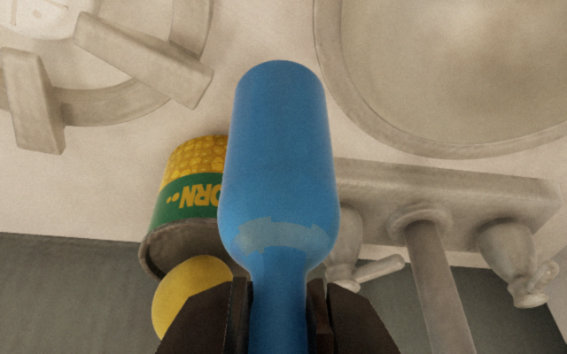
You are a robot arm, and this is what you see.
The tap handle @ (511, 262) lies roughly 7 inches from the fingertips.
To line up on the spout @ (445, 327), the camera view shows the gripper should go down.
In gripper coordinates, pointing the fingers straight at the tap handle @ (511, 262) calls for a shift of 5 inches right and 3 inches down.
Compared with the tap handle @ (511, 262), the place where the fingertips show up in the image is lower.
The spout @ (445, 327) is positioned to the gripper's right.
